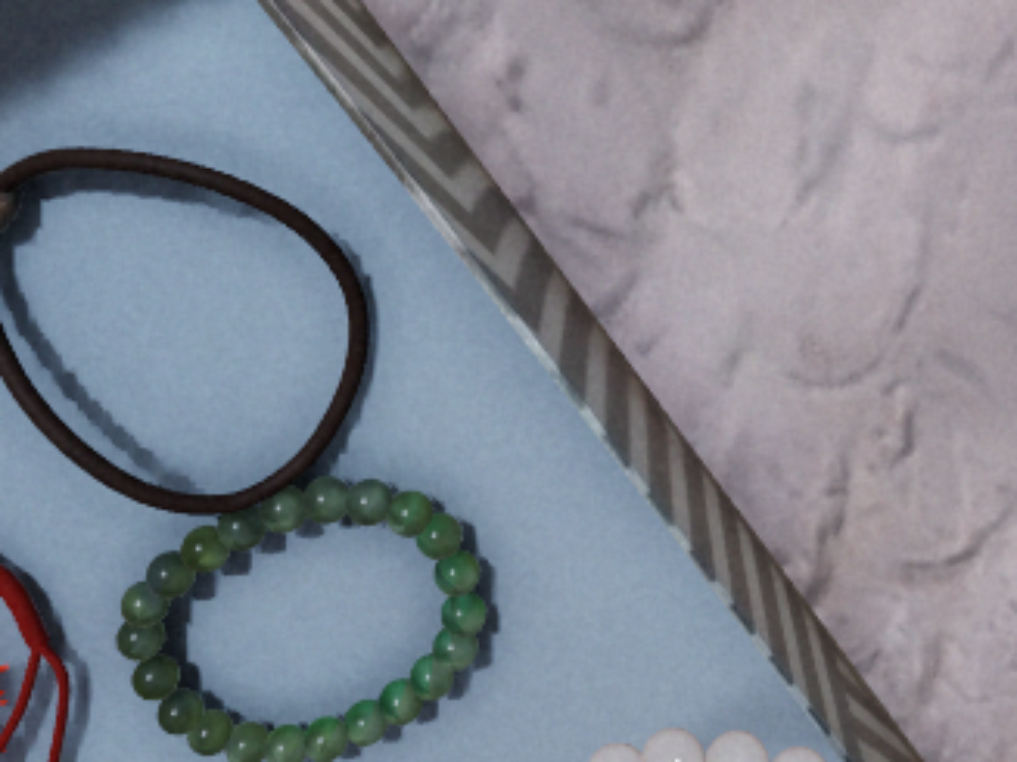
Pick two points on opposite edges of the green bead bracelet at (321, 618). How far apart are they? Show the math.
Physical size ≈ 6.5 cm
Endpoints: (141, 696), (472, 554)
Size in pixels = √((472 - 141)² + (696 - 554)²) = 360 px
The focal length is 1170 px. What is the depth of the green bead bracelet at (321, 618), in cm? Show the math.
Distance = focal length × physical size / size in pixels = 1170 × 6.5 / 360 = 21.1 cm
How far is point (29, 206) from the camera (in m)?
0.187
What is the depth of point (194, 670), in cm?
21.6
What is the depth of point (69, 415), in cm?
19.9
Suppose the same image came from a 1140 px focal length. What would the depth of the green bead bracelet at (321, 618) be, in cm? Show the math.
Distance = focal length × physical size / size in pixels = 1140 × 6.5 / 360 = 20.6 cm
